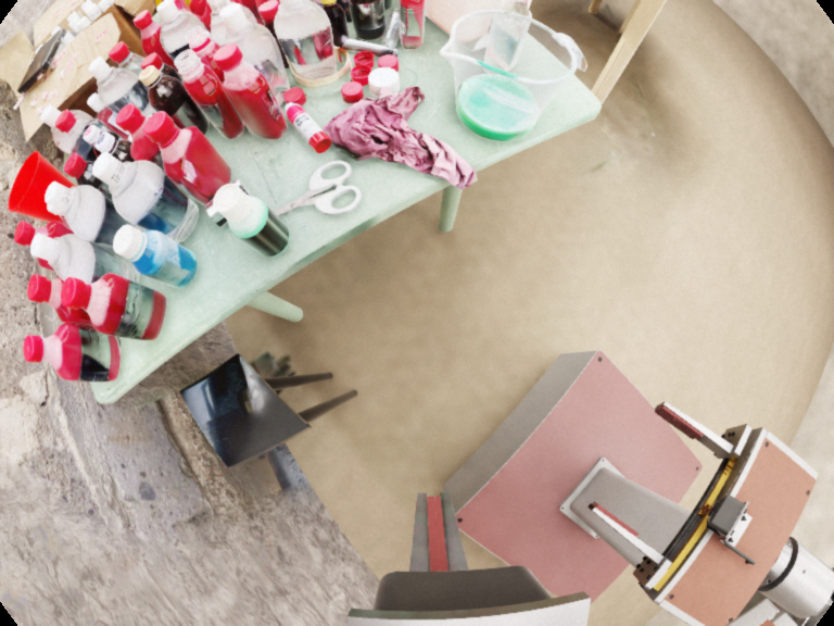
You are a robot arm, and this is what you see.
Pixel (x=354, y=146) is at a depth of 0.38 meters.
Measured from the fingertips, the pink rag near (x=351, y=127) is 0.41 meters away.
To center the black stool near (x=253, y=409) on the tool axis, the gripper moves 0.25 meters left and 0.11 meters down.
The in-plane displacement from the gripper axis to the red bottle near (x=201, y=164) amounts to 0.26 meters left and 0.23 meters up.
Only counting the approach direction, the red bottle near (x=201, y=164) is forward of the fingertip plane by 0.24 meters.
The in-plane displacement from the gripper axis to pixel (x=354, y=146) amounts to 0.08 meters left and 0.25 meters up.
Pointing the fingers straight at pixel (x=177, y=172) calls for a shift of 0.27 meters left and 0.21 meters up.
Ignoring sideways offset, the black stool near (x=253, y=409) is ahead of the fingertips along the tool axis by 0.35 meters.
